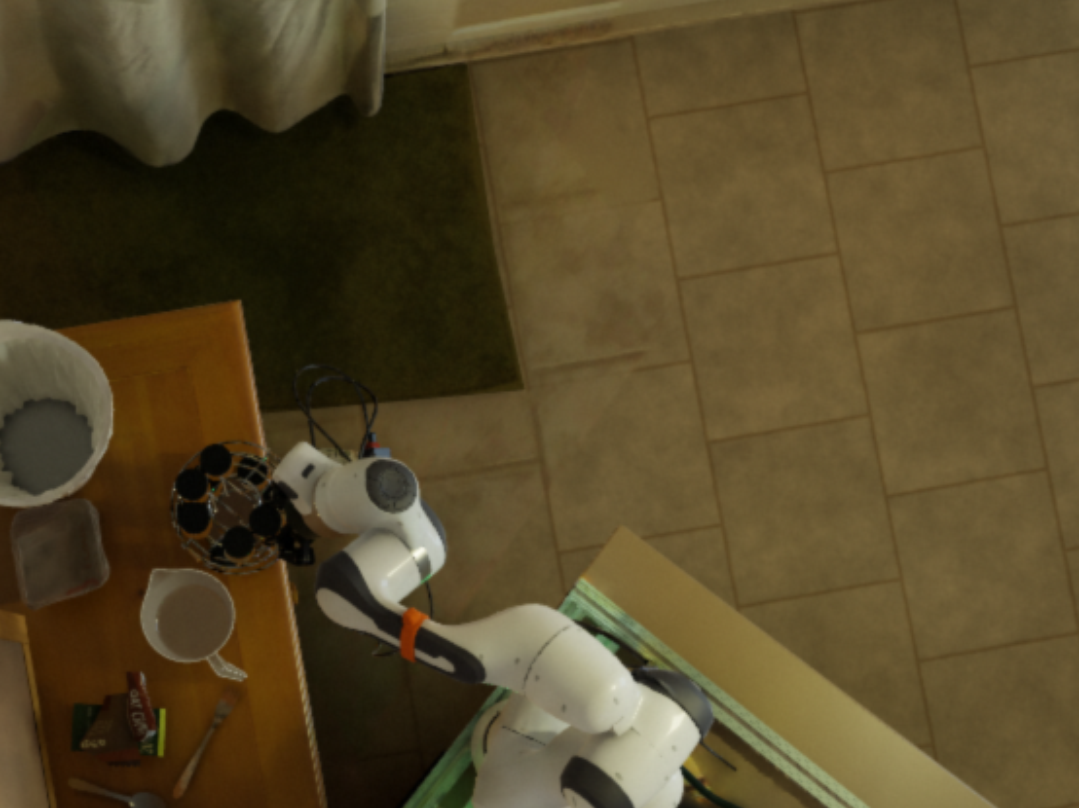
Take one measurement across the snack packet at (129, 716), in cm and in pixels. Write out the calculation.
Actual size ≈ 12.2 cm
Edge pixels: (105, 762), (145, 688)
Size in the image = sqrt((145 - 105)^2 + (762 - 688)^2) = 84 px
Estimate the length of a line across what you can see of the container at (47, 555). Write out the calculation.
Actual size ≈ 12.3 cm
Edge pixels: (16, 561), (101, 545)
Size in the image = sqrt((101 - 16)^2 + (561 - 545)^2) = 86 px
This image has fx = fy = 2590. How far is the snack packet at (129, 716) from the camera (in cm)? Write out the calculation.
Depth = focal length * actual size / size in the image = 2590 * 12.2 / 84 = 376.2 cm
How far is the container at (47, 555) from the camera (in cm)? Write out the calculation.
Depth = focal length * actual size / size in the image = 2590 * 12.3 / 86 = 370.4 cm
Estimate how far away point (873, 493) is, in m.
4.71
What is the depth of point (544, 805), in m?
3.41
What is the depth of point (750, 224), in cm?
474.9
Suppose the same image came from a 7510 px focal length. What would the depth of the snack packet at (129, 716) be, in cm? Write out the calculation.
Depth = focal length * actual size / size in the image = 7510 * 12.2 / 84 = 1090.7 cm
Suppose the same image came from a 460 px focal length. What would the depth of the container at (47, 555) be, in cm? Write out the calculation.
Depth = focal length * actual size / size in the image = 460 * 12.3 / 86 = 65.8 cm
